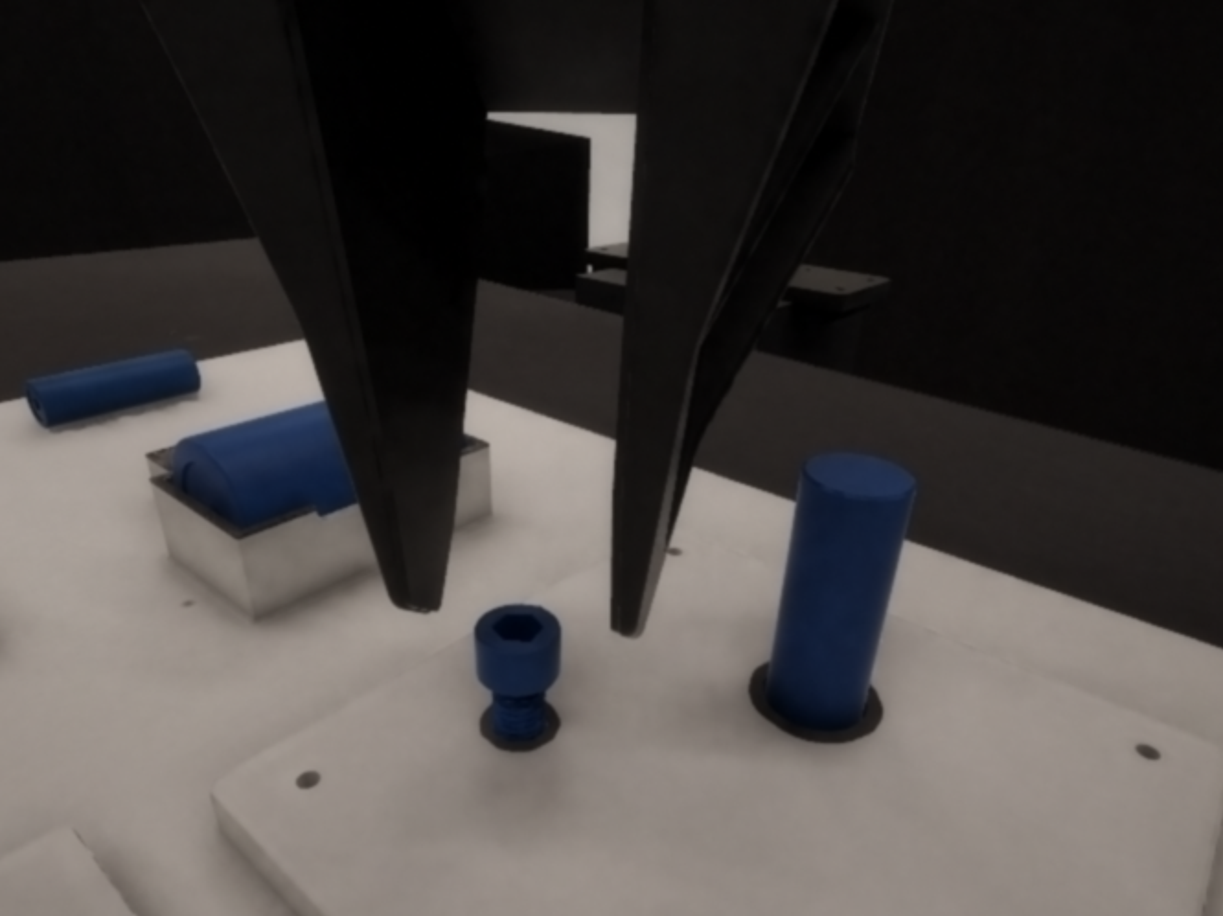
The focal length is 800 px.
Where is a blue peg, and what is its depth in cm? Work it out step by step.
Pixel: (828, 653)
Opposite edges: (816, 730), (862, 454)
Span in the image = sqrt((862 - 816)^2 + (730 - 454)^2) = 280 px
Actual span: about 4.4 cm
Depth = focal length * actual span / span in the image = 800 * 4.4 / 280 = 12.6 cm
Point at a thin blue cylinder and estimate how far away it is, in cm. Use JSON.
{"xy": [129, 392], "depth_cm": 26.4}
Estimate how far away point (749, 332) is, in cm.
11.1
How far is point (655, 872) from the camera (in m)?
0.103
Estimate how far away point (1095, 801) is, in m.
0.116
